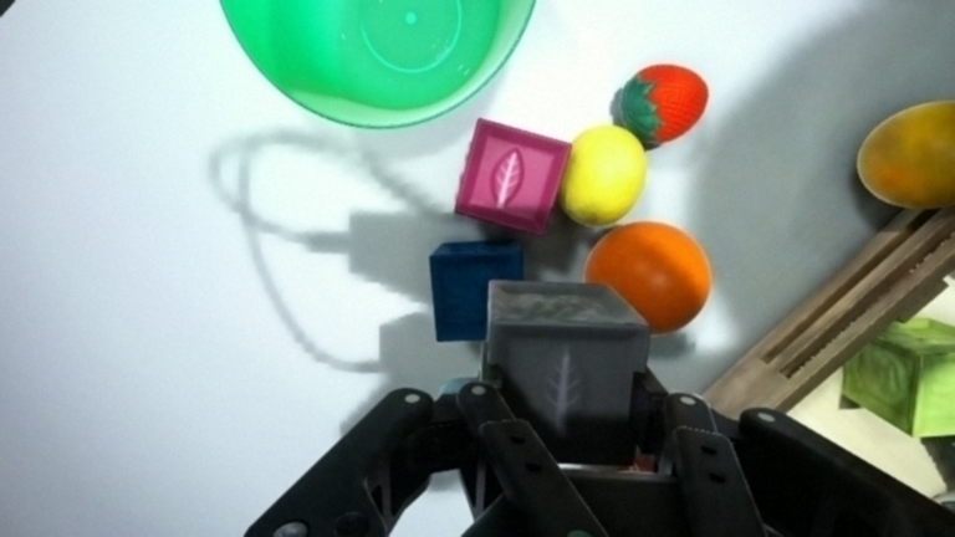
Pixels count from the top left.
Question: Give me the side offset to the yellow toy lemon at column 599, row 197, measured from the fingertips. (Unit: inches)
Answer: Should be 1.4 inches to the right.

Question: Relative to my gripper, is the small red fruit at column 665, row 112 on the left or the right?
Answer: The small red fruit at column 665, row 112? right.

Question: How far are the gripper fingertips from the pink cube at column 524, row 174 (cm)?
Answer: The pink cube at column 524, row 174 is 11.5 centimetres away.

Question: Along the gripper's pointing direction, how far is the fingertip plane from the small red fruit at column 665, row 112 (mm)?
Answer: 94 millimetres in the pointing direction.

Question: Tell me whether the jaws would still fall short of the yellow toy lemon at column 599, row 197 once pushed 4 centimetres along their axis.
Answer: yes

